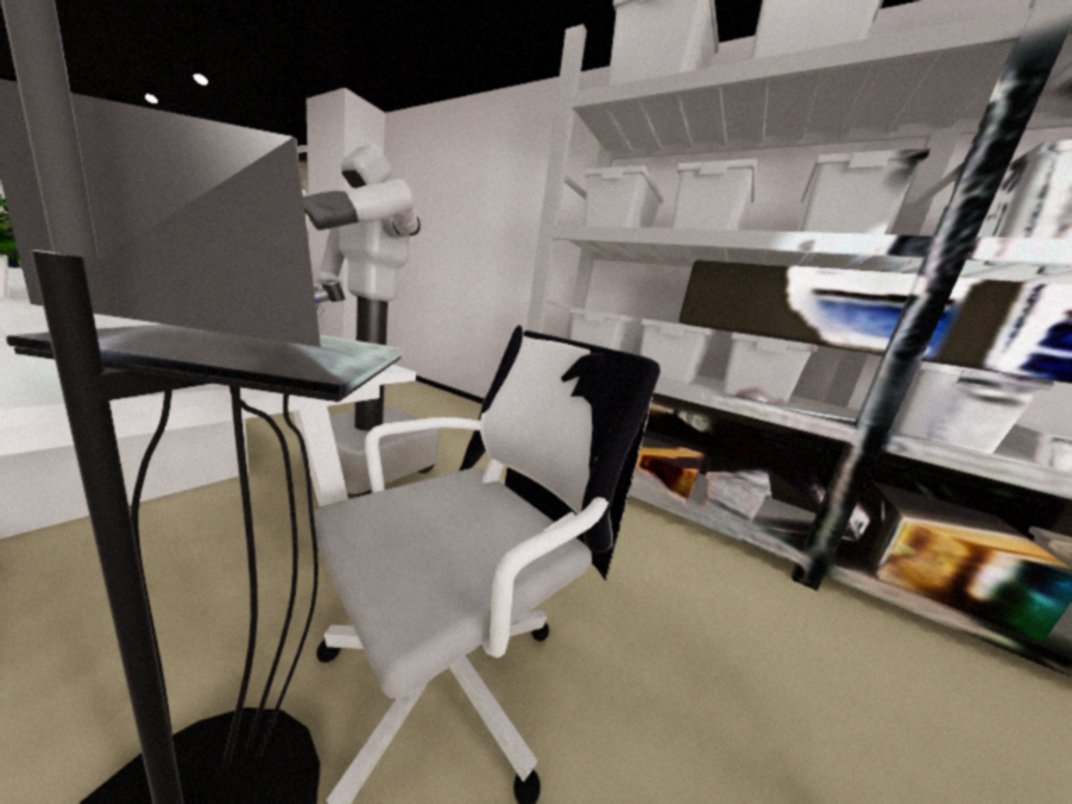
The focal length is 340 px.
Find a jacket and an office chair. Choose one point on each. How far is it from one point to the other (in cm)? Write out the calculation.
Jacket: pixel (631, 390), depth ≈ 71.4 cm
Office chair: pixel (429, 549), depth ≈ 67.2 cm
Offset across the image ≈ 51.7 cm
Depth offset = 71.4 - 67.2 = 4.2 cm
Distance = sqrt(offset across the image^2 + depth offset^2) = sqrt(51.7^2 + 4.2^2) = 51.9 cm
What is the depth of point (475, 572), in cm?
63.3
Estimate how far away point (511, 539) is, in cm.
73.8
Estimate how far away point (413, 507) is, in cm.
79.2
